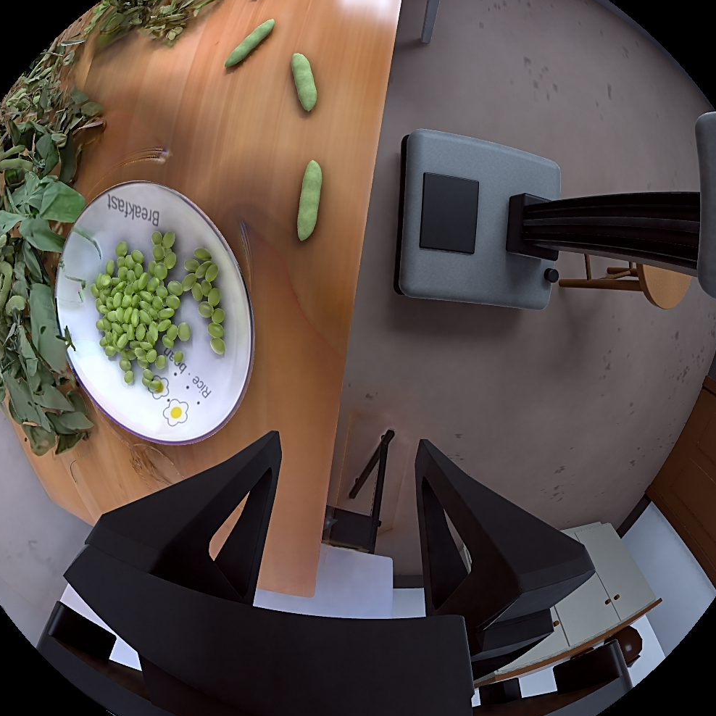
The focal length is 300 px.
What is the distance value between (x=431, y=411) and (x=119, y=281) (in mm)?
1070

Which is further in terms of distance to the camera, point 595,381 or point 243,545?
point 595,381

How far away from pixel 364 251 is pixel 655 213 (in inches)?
30.78

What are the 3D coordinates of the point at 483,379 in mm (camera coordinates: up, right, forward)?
(-81, 468, 1056)

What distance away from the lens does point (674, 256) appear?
0.21 m

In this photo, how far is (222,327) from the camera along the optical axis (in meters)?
0.20

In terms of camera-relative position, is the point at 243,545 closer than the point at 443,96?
Yes

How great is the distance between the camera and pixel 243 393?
188mm

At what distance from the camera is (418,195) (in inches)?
26.09

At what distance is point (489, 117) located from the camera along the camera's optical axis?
704mm

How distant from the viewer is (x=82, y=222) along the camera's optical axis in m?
0.14

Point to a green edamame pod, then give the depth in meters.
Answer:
(305, 227), 0.177 meters

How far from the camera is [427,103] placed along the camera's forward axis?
699 mm

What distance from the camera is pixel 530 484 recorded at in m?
1.28

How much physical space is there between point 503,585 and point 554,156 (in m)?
1.23

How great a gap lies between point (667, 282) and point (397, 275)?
806 mm

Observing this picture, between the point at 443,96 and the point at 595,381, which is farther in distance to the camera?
the point at 595,381

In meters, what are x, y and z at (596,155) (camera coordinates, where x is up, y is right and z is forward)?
(0.782, 0.934, 0.708)
